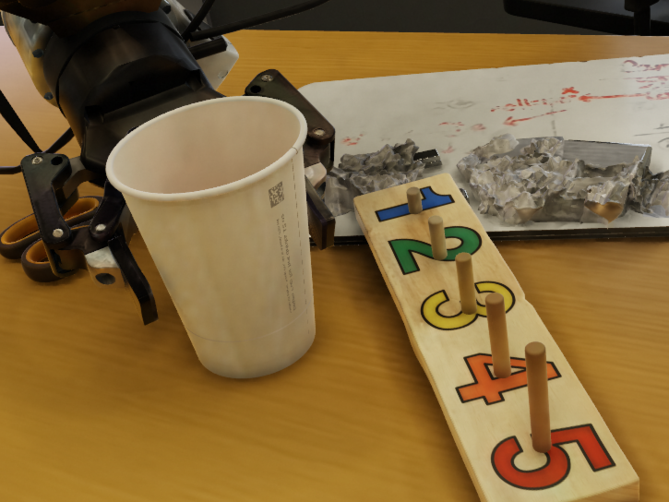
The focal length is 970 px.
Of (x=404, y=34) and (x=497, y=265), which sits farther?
(x=404, y=34)

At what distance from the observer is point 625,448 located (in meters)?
0.379

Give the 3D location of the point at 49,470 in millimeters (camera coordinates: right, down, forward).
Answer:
(-124, 96, 417)

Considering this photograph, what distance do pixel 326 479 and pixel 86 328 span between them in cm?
17.8

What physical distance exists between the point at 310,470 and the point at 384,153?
0.220 meters

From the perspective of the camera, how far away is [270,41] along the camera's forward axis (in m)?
0.807

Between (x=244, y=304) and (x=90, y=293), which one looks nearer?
(x=244, y=304)

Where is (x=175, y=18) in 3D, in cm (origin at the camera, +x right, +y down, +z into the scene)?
(-8.9, -13.0, 53.9)

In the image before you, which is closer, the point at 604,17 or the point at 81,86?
the point at 81,86

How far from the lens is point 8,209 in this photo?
63.1 cm

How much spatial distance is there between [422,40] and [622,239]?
0.314 metres

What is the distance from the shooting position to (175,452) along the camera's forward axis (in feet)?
1.360

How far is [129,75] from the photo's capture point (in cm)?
47.4

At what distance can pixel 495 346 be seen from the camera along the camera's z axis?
38.4cm

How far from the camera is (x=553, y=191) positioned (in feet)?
1.627

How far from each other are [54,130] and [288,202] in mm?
383

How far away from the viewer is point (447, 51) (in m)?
0.728
